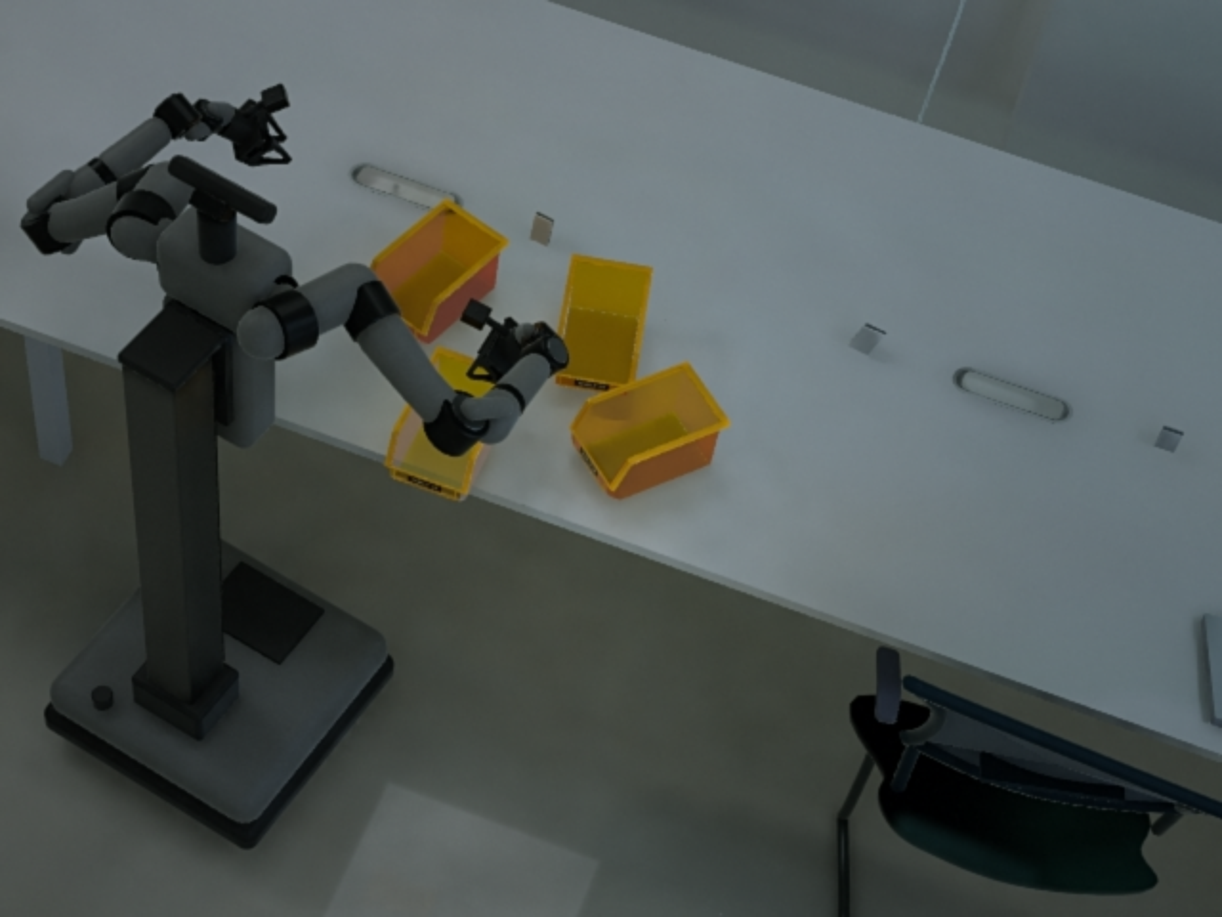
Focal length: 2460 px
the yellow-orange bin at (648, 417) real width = 0.25 m
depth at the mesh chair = 4.19 m
